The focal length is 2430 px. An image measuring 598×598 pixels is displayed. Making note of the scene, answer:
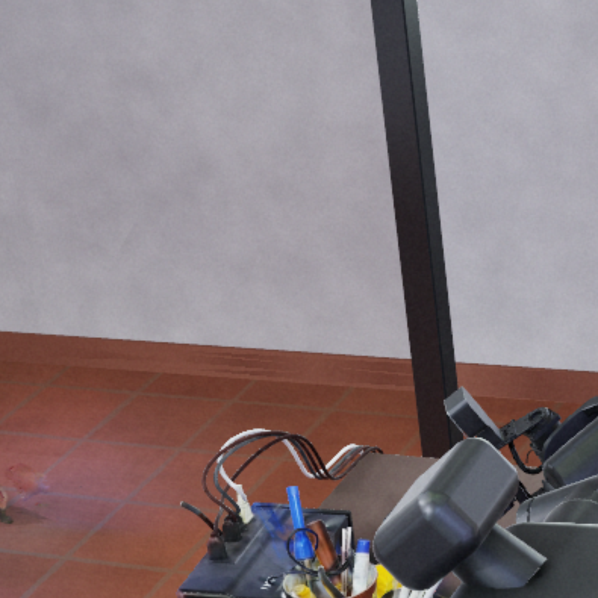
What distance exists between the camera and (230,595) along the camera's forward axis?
10.668ft

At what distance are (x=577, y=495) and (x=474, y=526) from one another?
266mm

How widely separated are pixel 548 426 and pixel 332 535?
62.1cm

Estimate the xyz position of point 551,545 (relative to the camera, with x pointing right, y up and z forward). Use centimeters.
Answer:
(25.0, -24.4, 239.9)

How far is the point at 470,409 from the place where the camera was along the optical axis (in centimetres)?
283.5

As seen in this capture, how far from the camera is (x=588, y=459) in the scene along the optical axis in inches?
108.88

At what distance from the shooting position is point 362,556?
3.23 meters

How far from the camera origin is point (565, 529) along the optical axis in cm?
242.5

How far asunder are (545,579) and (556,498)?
247 millimetres

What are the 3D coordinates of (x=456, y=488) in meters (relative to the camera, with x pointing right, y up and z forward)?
(0.151, -0.181, 2.325)

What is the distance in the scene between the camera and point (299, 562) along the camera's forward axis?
3224mm

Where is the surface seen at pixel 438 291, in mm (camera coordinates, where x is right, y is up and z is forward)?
(241, 13, 4205)

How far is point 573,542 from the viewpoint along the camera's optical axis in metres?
2.40

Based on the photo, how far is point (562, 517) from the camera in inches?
98.20

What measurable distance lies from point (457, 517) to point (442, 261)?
6.344 ft

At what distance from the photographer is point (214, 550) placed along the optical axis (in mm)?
3342
